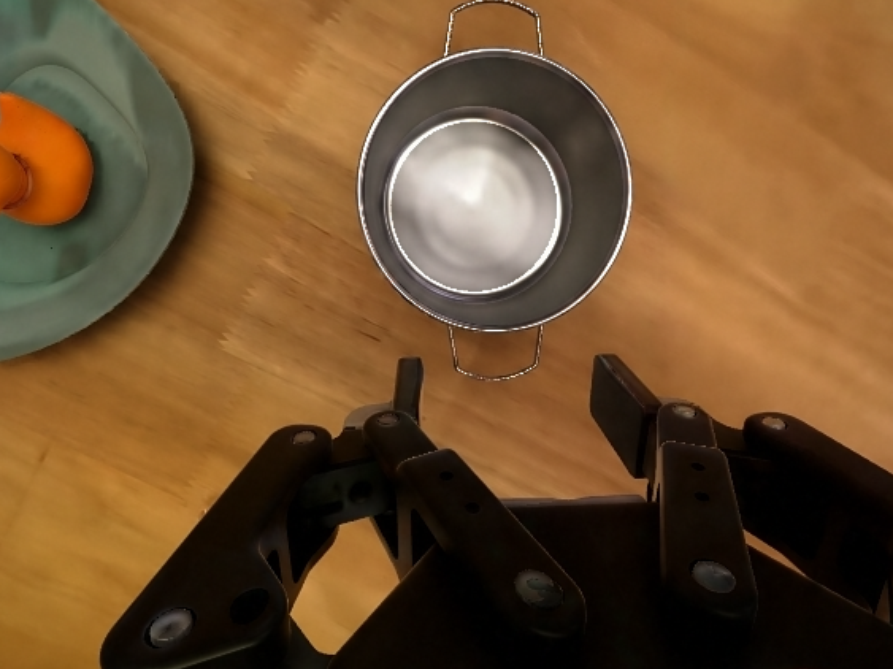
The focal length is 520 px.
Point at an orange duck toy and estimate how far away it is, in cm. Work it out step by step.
Position in the image: (32, 160)
Endpoints: (14, 95), (22, 221)
Span in pixels = √((22 - 14)² + (221 - 95)²) = 126 px
True span ≈ 4.9 cm
Distance from the camera = focal length × true span / span in pixels = 520 × 4.9 / 126 = 20.2 cm
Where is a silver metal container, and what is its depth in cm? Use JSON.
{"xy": [508, 232], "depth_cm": 24.5}
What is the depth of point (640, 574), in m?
0.081
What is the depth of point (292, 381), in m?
0.248
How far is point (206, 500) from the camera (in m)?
0.251
